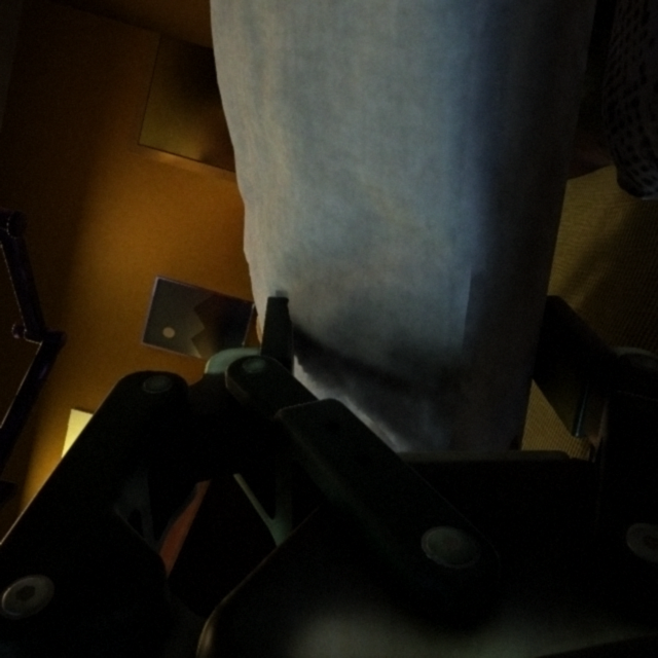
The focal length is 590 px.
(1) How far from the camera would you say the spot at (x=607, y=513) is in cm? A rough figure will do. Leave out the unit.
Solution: 8
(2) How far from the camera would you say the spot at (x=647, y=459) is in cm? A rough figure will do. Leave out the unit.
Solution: 9
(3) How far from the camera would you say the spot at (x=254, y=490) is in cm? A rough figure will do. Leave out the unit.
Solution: 12
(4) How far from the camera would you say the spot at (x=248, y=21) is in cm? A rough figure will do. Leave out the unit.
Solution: 12
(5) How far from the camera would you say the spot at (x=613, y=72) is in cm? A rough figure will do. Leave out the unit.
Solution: 29
